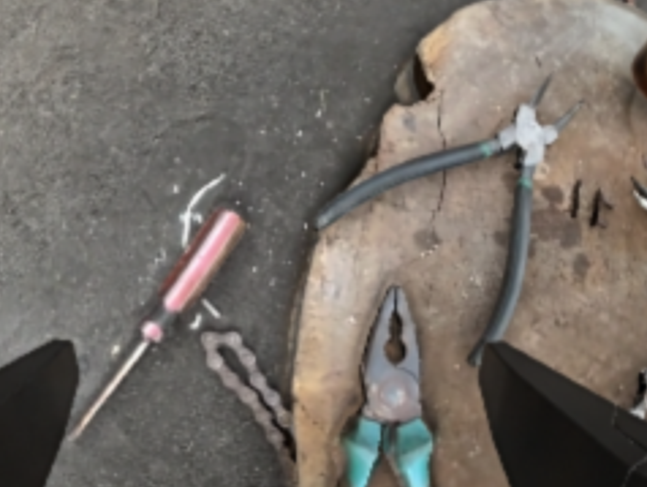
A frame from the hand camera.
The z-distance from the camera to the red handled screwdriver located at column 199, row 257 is 28.0 centimeters.
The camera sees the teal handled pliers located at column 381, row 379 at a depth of 22.5 centimeters.
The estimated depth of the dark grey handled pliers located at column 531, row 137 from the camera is 26.2 centimeters.
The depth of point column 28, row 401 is 8.8 centimeters.
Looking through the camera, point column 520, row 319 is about 24.5 centimeters away.
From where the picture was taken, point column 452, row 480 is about 22.4 centimeters away.
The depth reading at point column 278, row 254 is 30.3 centimeters.
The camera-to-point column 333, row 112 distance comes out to 32.6 centimeters.
